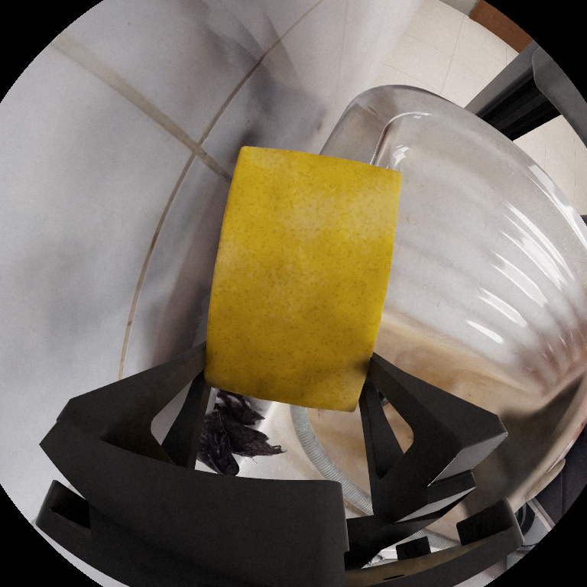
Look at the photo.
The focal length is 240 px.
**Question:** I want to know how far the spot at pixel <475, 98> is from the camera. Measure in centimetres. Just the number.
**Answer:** 31.1

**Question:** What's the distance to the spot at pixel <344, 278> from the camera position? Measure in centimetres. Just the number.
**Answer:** 9.3

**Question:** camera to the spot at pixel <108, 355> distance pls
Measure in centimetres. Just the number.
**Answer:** 17.1

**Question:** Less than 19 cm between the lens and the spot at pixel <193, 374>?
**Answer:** Yep.

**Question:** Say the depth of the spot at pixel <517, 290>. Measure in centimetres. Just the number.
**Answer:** 17.6

